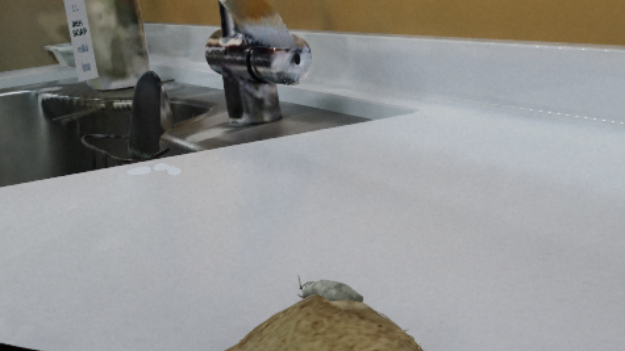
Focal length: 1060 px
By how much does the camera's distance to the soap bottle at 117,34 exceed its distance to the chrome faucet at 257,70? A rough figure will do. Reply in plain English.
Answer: The camera's distance to the soap bottle at 117,34 is greater than its distance to the chrome faucet at 257,70 by 44 cm.
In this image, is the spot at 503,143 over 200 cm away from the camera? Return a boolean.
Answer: false
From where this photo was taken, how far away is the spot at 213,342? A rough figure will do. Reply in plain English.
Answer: Judging by eye, the spot at 213,342 is 37 cm from the camera.
